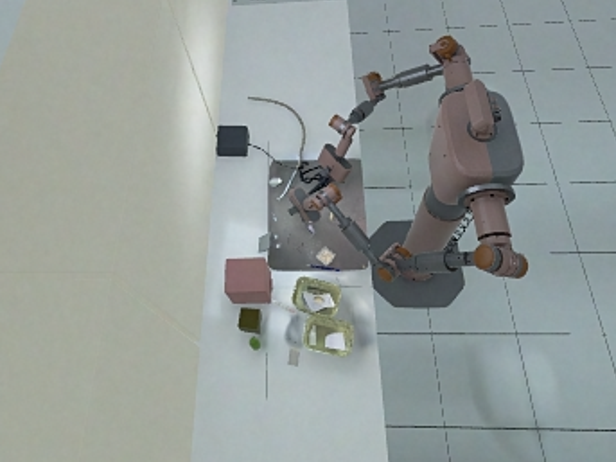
nearer of point <471, 141> and point <327, 322> = point <471, 141>
distant one of point <496, 184>, point <446, 222> = point <446, 222>
sensor-to-point <245, 135> distance (metres) = 2.14
distance point <446, 222> to point <336, 344> (metres) = 0.64
camera range to point <299, 301> (metres) = 1.98
line length point <471, 141> to point <327, 322> (metres) = 0.83
depth of point <336, 344> (metres) = 1.92
